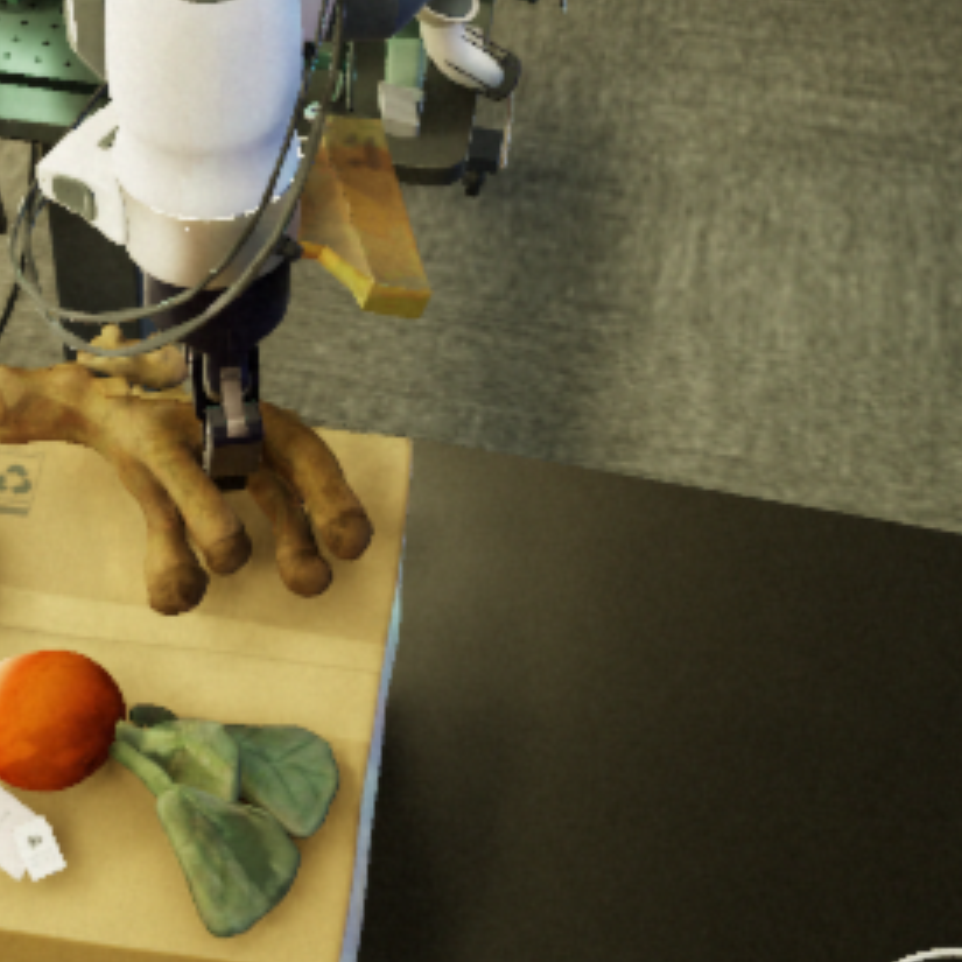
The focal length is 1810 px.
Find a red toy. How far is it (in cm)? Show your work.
Position in the image: (47, 736)
Edge pixels: (18, 654), (300, 860)
Apparent size = sqrt((300 - 18)^2 + (860 - 654)^2) = 349 px
Physical size: about 17.3 cm
Depth = focal length * physical size / apparent size = 1810 * 17.3 / 349 = 89.7 cm
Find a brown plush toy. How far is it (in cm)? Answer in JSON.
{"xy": [152, 435], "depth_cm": 98.3}
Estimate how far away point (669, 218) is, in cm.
270.4
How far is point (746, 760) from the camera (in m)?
1.241
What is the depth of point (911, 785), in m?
1.227
